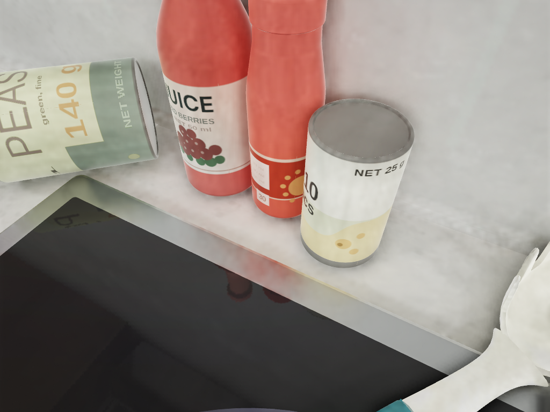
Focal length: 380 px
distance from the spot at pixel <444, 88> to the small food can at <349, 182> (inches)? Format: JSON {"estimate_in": 1.8}
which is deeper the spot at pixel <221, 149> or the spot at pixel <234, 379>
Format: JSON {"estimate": "spot at pixel <221, 149>"}
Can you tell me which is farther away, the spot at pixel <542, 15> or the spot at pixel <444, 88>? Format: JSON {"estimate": "spot at pixel <444, 88>"}
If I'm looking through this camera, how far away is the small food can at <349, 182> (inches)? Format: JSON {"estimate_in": 3.9}
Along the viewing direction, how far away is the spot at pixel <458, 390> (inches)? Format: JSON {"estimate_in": 3.6}
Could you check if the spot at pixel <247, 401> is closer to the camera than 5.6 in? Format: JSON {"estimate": true}
